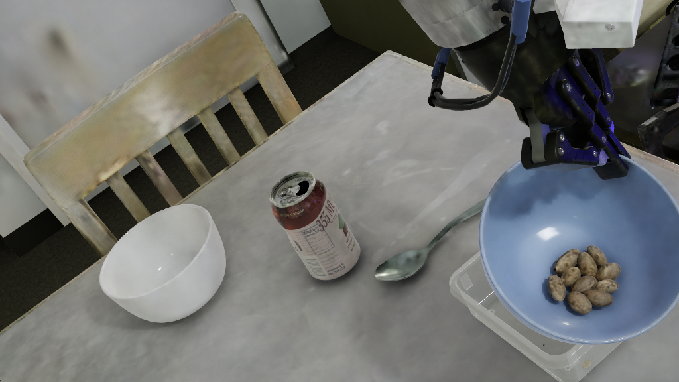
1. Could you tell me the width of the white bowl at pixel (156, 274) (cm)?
about 14.3 cm
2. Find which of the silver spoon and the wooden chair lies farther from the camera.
the wooden chair
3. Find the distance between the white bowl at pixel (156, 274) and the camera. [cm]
about 99.4 cm
